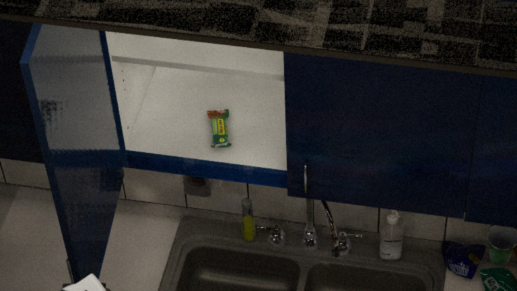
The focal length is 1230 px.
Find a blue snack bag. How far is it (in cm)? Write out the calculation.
Position in the image: (455, 261)
Endpoints: (458, 275), (464, 243)
Span in pixels = √((464 − 458)² + (275 − 243)²) = 33 px
Physical span ≈ 10.0 cm
Depth = focal length × physical span / span in pixels = 1230 × 10.0 / 33 = 372.7 cm
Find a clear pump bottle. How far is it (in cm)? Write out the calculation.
Position in the image: (387, 249)
Endpoints: (380, 235), (402, 235)
Span in pixels = 402 − 380 = 22 px
Physical span ≈ 6.4 cm
Depth = focal length × physical span / span in pixels = 1230 × 6.4 / 22 = 357.8 cm
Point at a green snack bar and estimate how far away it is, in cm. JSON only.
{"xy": [218, 128], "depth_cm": 321.2}
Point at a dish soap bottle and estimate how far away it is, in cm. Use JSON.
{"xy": [249, 225], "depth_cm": 373.8}
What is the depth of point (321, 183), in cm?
310.7
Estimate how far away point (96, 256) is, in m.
2.978
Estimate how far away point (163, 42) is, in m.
2.994
